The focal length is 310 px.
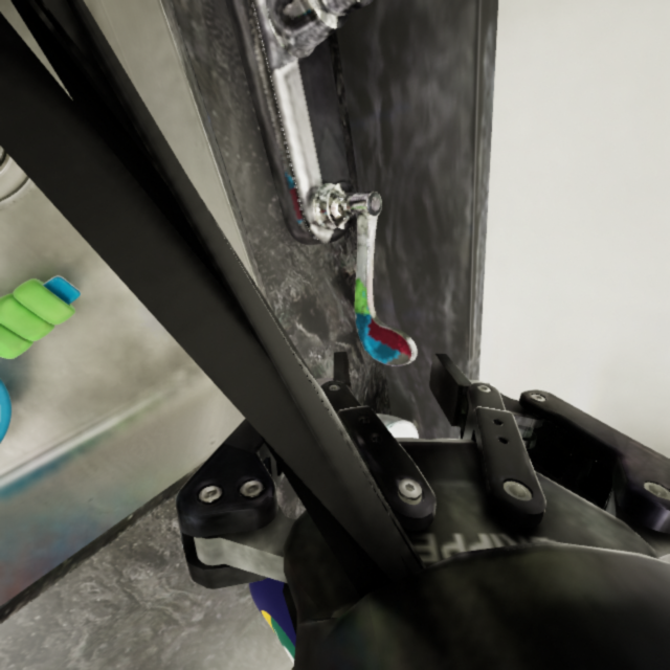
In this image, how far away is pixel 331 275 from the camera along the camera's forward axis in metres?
0.270

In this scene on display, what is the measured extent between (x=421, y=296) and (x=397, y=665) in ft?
0.841

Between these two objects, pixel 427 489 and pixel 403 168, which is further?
pixel 403 168

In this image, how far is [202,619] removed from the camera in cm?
27.2

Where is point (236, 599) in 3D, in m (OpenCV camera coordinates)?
(-0.095, 0.255, 0.294)

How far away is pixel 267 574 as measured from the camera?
0.073 metres

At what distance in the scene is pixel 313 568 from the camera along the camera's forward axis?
0.061 meters

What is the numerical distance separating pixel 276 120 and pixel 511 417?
0.201 metres

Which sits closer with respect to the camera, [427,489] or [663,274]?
[427,489]

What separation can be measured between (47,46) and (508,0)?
23.0 cm

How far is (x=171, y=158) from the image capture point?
3.2cm

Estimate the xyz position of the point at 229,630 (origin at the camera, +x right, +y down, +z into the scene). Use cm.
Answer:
(-10.3, 29.0, 30.0)

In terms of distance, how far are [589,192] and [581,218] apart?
14 mm

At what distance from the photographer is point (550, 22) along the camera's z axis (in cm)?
15.3

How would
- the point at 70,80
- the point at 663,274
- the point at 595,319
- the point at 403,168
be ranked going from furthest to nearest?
the point at 403,168 > the point at 595,319 > the point at 663,274 > the point at 70,80

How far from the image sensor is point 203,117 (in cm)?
18.1

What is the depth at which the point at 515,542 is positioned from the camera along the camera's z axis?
6.6 cm
